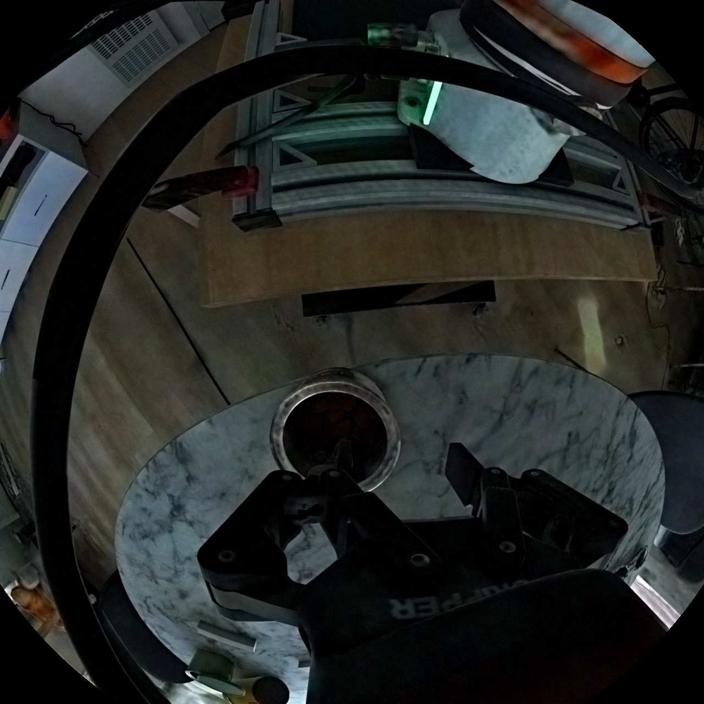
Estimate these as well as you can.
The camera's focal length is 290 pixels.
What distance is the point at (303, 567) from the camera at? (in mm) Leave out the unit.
256
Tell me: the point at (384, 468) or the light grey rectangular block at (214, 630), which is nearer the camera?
point at (384, 468)
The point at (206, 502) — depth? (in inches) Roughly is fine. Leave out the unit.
10
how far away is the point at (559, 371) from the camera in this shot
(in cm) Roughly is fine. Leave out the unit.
24
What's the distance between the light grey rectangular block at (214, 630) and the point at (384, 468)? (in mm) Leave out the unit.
432
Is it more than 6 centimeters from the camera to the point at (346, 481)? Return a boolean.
true
